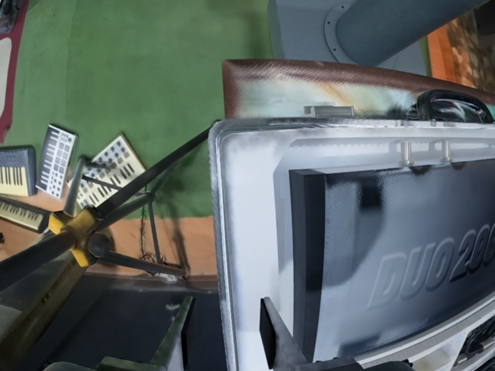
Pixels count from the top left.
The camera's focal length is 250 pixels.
the black tripod stand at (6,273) L/R of the gripper: Left.
the point at (350,316) from fingertips, gripper axes: Right 10.2cm, down 1.5cm, forward 0.6cm.
sideways and up-down gripper shift to the point at (473,304): Right 30.2cm, down 5.8cm.
the point at (427,304) left or right of hand: Right.
the black tripod stand axial distance ahead of gripper: 6.1cm.
the point at (473,304) forward separation from the jaw tips along the gripper's axis: 1.3cm.
